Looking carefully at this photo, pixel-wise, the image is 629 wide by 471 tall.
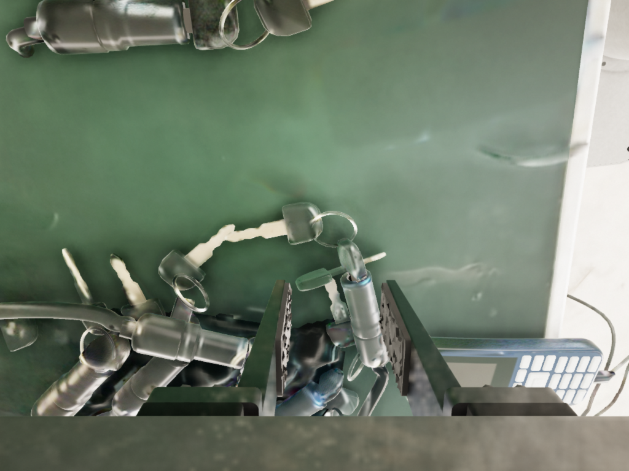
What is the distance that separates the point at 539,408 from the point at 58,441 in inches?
4.01

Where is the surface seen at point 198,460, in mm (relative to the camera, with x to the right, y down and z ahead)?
(-21, 42, 80)

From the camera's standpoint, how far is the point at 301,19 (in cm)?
17.4

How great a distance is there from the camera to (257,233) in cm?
23.1

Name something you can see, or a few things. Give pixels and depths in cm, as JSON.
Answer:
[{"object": "switch", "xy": [177, 336], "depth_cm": 21.8}]

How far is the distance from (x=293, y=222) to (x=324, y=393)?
4.43 inches

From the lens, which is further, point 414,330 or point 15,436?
point 414,330

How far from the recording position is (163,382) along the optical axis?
0.768 feet

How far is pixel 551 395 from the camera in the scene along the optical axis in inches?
4.09

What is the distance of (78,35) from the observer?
0.573ft

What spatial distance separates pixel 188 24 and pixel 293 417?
164 millimetres

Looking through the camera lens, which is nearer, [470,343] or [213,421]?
[213,421]

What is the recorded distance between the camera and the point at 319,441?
3.35 inches

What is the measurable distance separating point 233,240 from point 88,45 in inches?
4.29

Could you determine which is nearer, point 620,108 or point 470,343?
point 470,343

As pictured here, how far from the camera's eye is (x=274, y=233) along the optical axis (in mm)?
230

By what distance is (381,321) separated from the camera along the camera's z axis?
19.0 cm

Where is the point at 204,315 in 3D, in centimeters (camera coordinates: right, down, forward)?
(-6.6, 4.8, 26.3)
